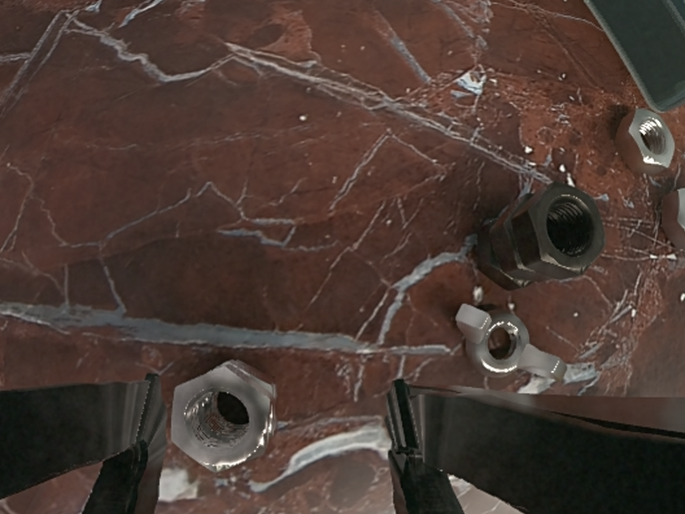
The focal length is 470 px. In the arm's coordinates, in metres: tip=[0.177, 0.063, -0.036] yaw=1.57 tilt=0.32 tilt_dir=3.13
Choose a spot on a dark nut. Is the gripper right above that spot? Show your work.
Dark nut: at (515, 265)
Where the gripper would land: (287, 384)
Offset right in the image: about 0.065 m
Offset up in the image: about 0.034 m
Image right, in the arm's axes = (cos(yaw), sin(yaw)) = (cos(1.57), sin(1.57)) = (0.001, 1.000)
Image up, in the arm's axes = (-sin(yaw), cos(yaw)) = (-1.000, 0.001)
Move = offset right * image right + offset up * image up = 0.065 * (0.001, 1.000) + 0.034 * (-1.000, 0.001) = (-0.034, 0.065) m
Goal = tip + move = (0.177, 0.063) + (-0.034, 0.065) = (0.143, 0.128) m
Length of the move = sqrt((-0.034)^2 + 0.065^2) = 0.073 m
Lined up (within 0.02 m)? 0.073 >= 0.02, so no
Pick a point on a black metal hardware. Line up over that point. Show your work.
Black metal hardware: at (489, 260)
Where the gripper would land: (287, 384)
Offset right in the image: about 0.062 m
Offset up in the image: about 0.038 m
Image right, in the arm's axes = (cos(yaw), sin(yaw)) = (cos(1.57), sin(1.57)) = (0.001, 1.000)
Image up, in the arm's axes = (-sin(yaw), cos(yaw)) = (-1.000, 0.001)
Move = offset right * image right + offset up * image up = 0.062 * (0.001, 1.000) + 0.038 * (-1.000, 0.001) = (-0.038, 0.062) m
Goal = tip + move = (0.177, 0.063) + (-0.038, 0.062) = (0.139, 0.125) m
Length of the move = sqrt((-0.038)^2 + 0.062^2) = 0.073 m
Lined up before the move (within 0.02 m)? 0.073 >= 0.02, so no
